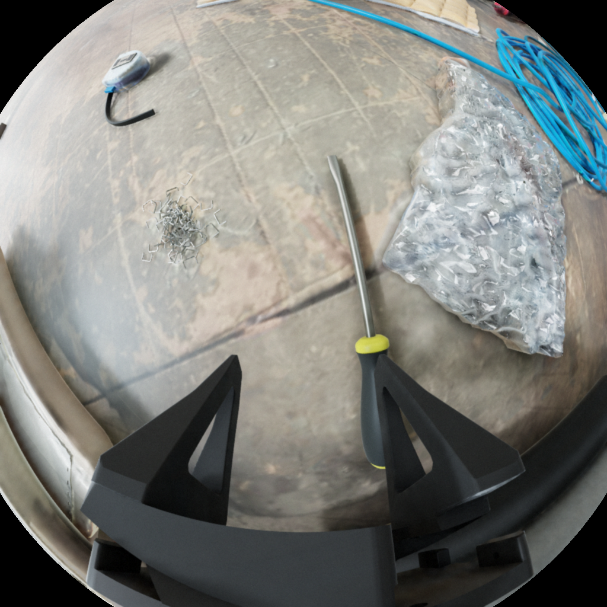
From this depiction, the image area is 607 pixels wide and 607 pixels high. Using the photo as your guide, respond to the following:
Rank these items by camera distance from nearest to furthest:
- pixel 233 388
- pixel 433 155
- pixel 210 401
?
pixel 210 401 < pixel 233 388 < pixel 433 155

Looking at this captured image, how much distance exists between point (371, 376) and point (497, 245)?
15.1cm

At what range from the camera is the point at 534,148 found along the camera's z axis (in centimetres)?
14.8

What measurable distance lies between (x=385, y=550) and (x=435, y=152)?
213 millimetres

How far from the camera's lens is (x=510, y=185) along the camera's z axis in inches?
5.70

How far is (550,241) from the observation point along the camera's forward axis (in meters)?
0.149

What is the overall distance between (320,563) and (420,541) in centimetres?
6.4

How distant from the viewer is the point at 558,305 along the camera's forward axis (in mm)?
142

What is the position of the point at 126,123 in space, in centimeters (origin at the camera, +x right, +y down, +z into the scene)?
(-20.5, -20.8, 17.8)

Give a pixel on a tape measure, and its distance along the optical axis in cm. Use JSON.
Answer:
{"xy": [147, 115], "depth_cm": 17.7}

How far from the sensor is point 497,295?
157mm

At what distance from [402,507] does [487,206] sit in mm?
210

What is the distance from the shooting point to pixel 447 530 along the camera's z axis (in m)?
0.053

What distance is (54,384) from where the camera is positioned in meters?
0.155

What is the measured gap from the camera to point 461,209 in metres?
0.153

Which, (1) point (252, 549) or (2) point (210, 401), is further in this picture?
(2) point (210, 401)

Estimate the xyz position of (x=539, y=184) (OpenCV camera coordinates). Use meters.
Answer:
(0.238, -0.120, 0.146)

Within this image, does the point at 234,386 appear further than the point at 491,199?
No
